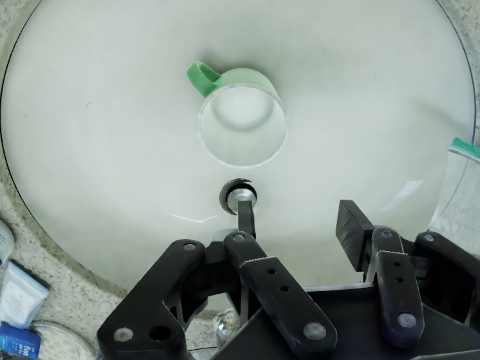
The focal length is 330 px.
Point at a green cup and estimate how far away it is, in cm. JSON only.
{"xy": [227, 113], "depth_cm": 34.4}
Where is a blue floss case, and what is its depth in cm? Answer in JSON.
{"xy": [9, 343], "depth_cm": 28.3}
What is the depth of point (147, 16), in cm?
28.5
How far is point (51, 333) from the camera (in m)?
0.311
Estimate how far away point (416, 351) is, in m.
0.068
